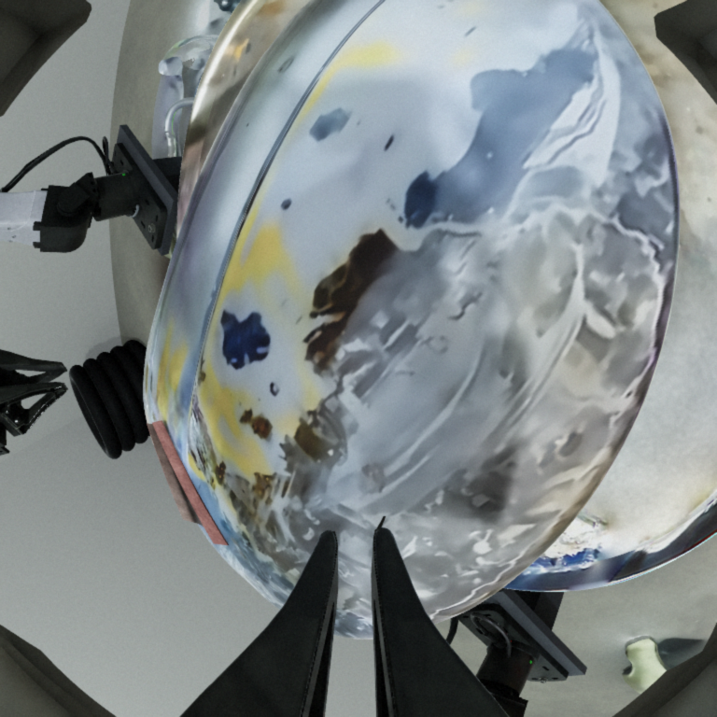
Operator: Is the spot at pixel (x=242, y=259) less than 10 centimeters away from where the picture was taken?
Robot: no
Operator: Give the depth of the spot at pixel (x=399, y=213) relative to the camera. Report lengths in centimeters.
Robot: 12.4 centimeters
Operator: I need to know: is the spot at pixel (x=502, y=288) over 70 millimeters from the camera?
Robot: yes
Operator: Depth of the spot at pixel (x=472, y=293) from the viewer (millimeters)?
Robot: 115 millimeters
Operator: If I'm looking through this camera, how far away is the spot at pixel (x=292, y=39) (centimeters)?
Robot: 17.9 centimeters
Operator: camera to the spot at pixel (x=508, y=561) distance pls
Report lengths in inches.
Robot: 5.0 inches
